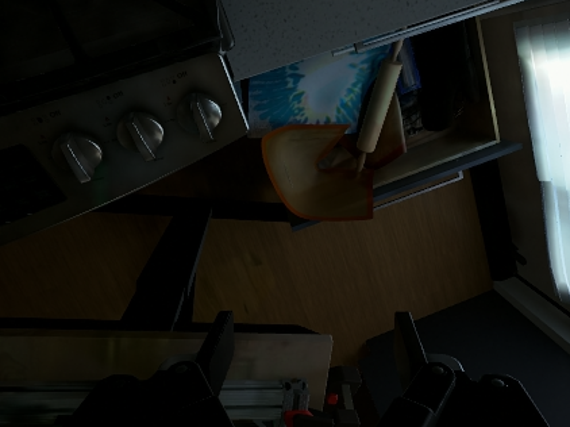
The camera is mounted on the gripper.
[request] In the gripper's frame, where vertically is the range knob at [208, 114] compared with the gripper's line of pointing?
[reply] 70mm up
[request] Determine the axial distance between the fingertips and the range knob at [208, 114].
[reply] 316mm
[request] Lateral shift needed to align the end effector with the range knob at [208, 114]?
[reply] 134mm to the left
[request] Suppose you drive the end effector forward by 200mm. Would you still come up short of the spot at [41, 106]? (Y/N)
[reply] Y
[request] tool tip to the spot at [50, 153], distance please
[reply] 426mm
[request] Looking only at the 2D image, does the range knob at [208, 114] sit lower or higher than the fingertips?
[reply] higher
